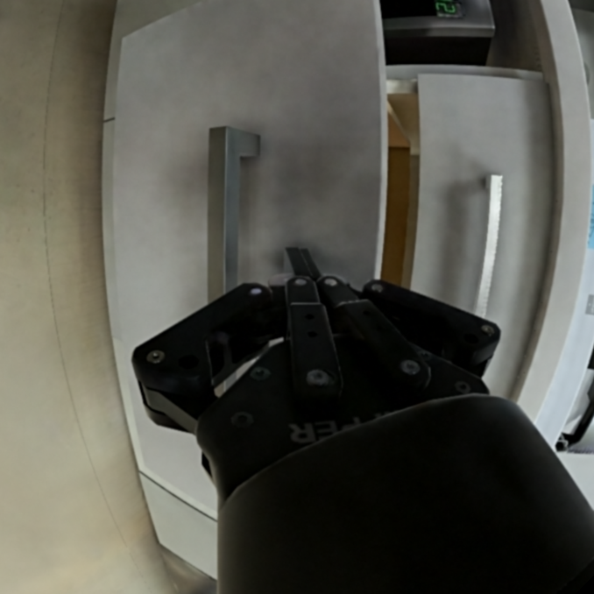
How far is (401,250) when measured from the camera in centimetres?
62.2

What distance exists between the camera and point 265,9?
141 millimetres

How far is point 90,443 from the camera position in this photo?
72.2 cm

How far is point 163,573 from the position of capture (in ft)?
3.713

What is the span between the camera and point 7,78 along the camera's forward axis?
337 mm

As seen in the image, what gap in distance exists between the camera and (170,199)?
0.679ft

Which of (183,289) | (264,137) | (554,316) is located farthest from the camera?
(554,316)

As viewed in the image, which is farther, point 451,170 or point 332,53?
point 451,170

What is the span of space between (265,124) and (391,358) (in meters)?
0.143

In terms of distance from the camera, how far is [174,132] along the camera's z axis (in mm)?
191

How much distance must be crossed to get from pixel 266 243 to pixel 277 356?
102mm

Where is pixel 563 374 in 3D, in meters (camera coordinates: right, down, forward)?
(0.433, 0.142, 0.406)

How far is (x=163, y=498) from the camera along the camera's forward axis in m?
0.765

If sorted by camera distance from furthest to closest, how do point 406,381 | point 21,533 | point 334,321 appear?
point 21,533
point 334,321
point 406,381

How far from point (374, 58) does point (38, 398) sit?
0.842m

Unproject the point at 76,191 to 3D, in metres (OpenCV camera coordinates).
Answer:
(-0.474, -0.218, 0.569)

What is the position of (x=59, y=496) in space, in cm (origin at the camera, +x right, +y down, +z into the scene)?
(-61.2, 59.1, 62.7)

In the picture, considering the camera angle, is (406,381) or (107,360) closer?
(406,381)

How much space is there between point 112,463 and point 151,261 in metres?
0.901

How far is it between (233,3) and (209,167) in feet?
0.398

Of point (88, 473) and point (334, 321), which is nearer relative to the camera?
point (334, 321)

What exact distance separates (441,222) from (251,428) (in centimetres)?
32.0

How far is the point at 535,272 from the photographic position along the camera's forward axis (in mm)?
294
